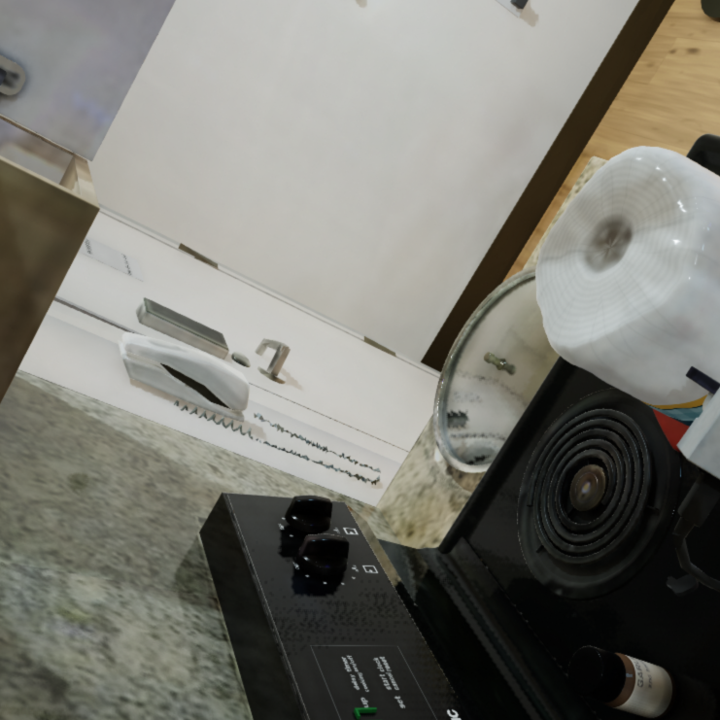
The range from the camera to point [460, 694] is 30.1 in.
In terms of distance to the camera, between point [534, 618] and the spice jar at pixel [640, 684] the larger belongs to point [534, 618].
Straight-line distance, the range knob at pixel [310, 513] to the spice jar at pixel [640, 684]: 14.3 in.
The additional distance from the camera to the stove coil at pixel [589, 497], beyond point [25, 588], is 6.6 in.
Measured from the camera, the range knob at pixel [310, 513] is 37.1 in away.
